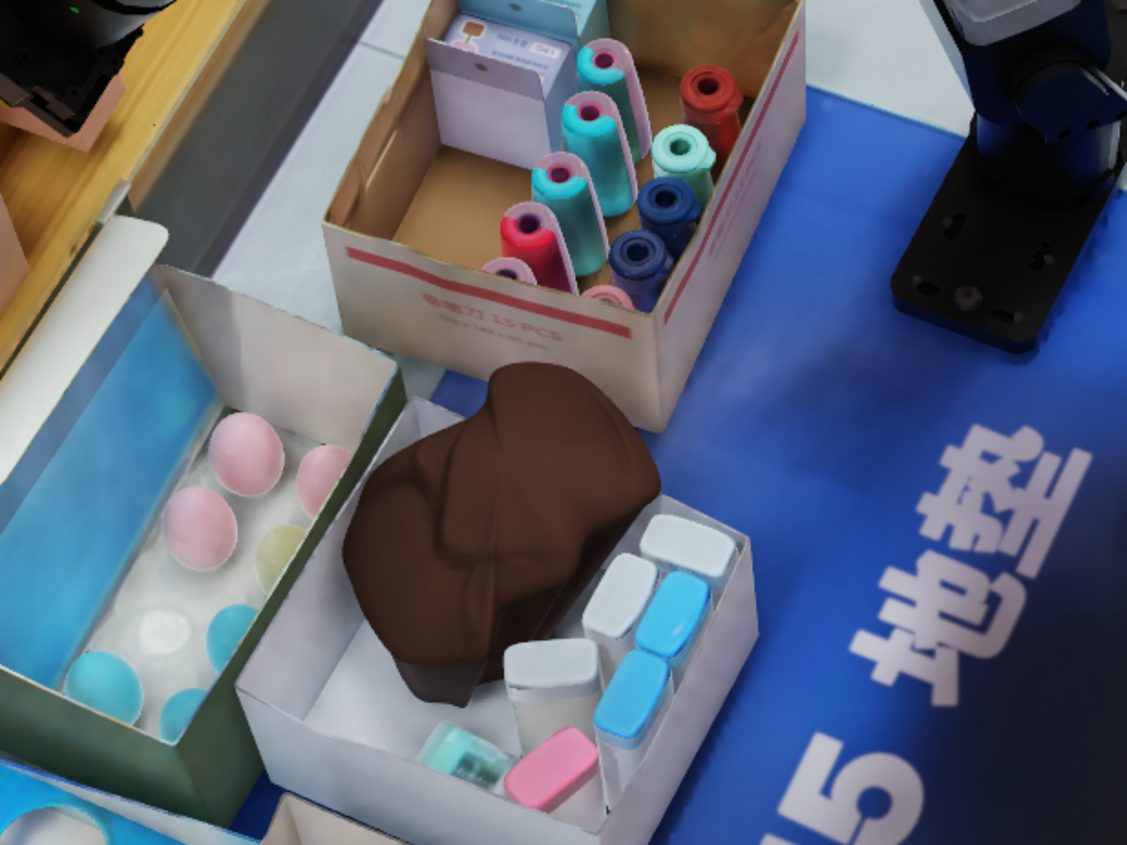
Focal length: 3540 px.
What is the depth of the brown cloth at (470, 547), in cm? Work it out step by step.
True size ≈ 13.1 cm
Endpoints: (372, 627), (628, 419)
Size in pixels = √((628 - 372)² + (627 - 419)²) = 330 px
Depth = focal length · true size / size in pixels = 3540 · 13.1 / 330 = 140.5 cm
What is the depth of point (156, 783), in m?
1.396
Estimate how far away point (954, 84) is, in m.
1.607
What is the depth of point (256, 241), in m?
1.580
